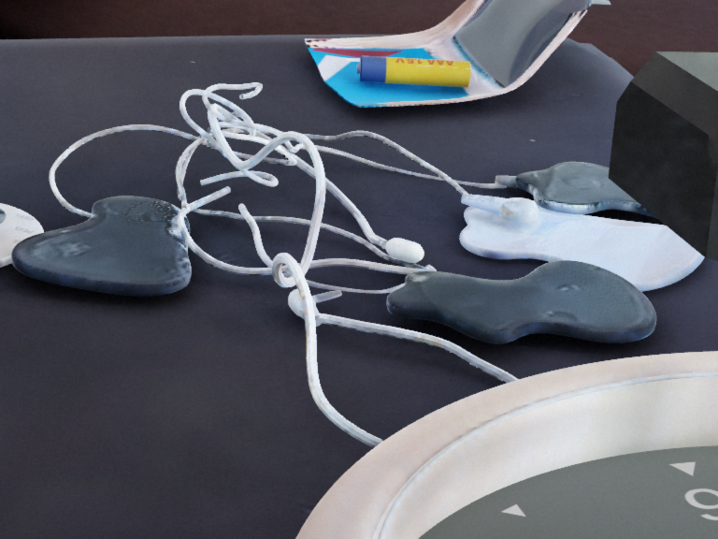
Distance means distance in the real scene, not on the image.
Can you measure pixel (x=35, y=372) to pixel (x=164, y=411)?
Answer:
1.7 inches
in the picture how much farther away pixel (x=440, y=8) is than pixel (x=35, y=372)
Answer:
22.7 inches
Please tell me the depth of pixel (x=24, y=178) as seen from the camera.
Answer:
30.0 inches
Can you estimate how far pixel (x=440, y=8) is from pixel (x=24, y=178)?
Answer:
18.8 inches
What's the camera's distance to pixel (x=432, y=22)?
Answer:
46.6 inches
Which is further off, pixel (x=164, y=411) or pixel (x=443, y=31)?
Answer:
Pixel (x=443, y=31)
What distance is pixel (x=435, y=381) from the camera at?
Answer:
24.6 inches
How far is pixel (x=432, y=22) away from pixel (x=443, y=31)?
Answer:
10.8 inches
